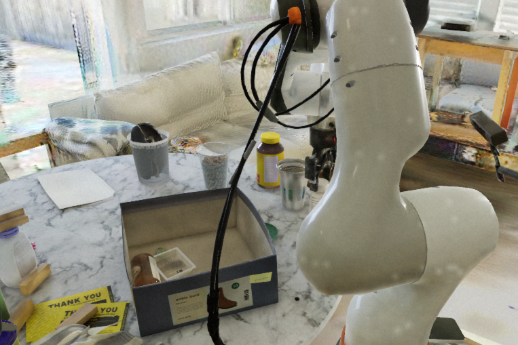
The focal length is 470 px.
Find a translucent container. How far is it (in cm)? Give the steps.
Location: (153, 167)
Endpoints: (134, 160), (168, 155)
Span in pixels = √((168 − 134)² + (160 − 155)²) = 34 px
Physical span ≈ 9.4 cm
Distance from the camera = focal length × physical span / span in pixels = 470 × 9.4 / 34 = 129.9 cm
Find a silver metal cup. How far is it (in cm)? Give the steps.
Location: (289, 174)
Endpoints: (289, 158), (297, 210)
Span in pixels = √((297 − 289)² + (210 − 158)²) = 53 px
Physical span ≈ 14.6 cm
Distance from the camera = focal length × physical span / span in pixels = 470 × 14.6 / 53 = 129.5 cm
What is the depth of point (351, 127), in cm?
52.7
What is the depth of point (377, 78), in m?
0.51
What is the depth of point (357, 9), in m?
0.52
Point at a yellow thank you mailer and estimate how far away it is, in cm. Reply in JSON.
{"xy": [83, 298], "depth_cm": 94.3}
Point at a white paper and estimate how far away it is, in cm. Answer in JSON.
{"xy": [84, 189], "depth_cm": 132.3}
